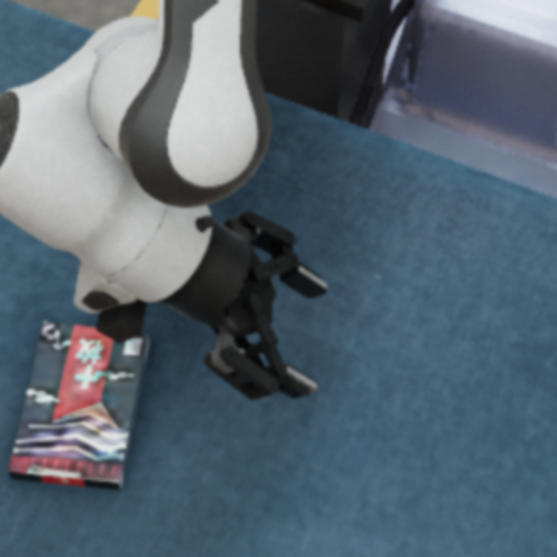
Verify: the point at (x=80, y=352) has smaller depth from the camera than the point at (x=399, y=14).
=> Yes
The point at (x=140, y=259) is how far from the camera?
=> 1.04 m
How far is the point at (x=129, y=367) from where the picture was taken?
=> 1.29 m
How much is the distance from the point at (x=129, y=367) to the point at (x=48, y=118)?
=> 0.36 m
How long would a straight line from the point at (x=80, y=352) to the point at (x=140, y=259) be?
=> 0.28 m
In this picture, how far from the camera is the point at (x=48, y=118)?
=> 0.98 m
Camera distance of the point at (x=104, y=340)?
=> 1.30 m
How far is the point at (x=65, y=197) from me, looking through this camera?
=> 0.99 m
